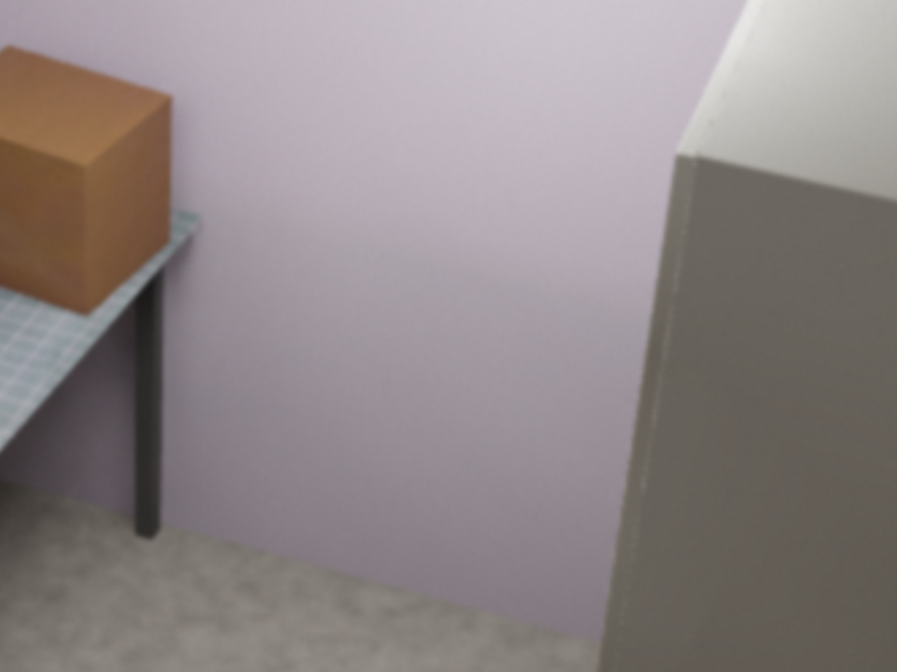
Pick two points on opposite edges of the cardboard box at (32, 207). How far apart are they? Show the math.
Physical size ≈ 40.4 cm
Opposite edges: (7, 289), (77, 65)
Size in pixels = sqrt((77 - 7)^2 + (289 - 65)^2) = 235 px
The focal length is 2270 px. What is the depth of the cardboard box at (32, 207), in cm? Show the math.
Depth = focal length * physical size / size in pixels = 2270 * 40.4 / 235 = 390.2 cm
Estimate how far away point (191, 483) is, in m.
4.454
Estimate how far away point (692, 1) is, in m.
3.609
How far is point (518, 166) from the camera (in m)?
3.861
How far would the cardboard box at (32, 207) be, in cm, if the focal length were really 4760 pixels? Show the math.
Depth = focal length * physical size / size in pixels = 4760 * 40.4 / 235 = 818.3 cm
